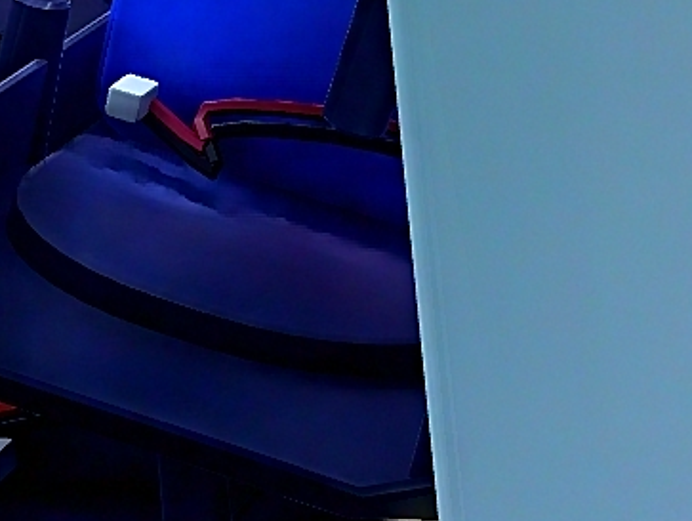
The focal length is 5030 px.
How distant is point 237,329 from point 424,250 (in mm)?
97

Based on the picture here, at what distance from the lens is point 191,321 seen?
509mm

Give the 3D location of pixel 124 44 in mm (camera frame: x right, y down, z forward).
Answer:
(-24, -23, 546)

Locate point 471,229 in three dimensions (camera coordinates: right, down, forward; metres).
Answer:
(0.010, -0.002, 0.410)

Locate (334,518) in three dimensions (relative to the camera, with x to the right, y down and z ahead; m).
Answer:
(-0.001, 0.028, 0.543)

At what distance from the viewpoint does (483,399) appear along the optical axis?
0.415 m

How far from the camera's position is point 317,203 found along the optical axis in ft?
1.785

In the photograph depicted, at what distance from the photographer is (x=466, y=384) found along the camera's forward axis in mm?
415

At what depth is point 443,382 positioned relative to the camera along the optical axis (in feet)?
1.365

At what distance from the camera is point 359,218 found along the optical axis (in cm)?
54.3

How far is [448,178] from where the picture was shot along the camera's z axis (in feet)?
1.345

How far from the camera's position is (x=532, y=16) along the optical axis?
40.2cm

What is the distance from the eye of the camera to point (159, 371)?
0.501 metres

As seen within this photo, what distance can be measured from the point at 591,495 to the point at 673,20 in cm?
4.2
